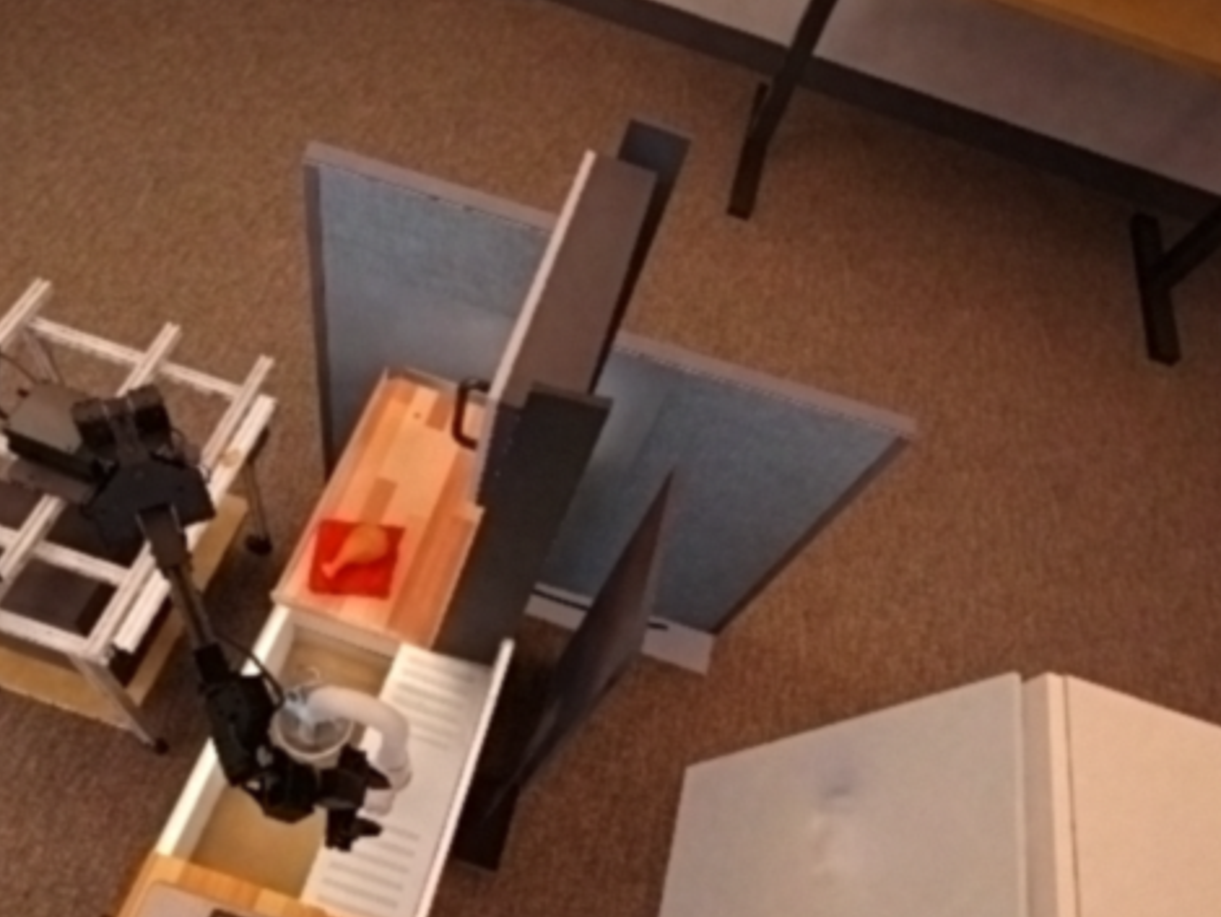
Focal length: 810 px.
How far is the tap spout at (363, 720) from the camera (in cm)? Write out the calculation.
Physical span ≈ 10.8 cm
Opposite edges: (317, 691), (407, 748)
Apparent span = √((407 − 317)² + (748 − 691)²) = 107 px
Depth = focal length × physical span ÷ apparent span = 810 × 10.8 ÷ 107 = 81.8 cm
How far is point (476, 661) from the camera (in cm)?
101.9
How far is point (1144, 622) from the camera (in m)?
1.908
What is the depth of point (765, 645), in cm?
171.4
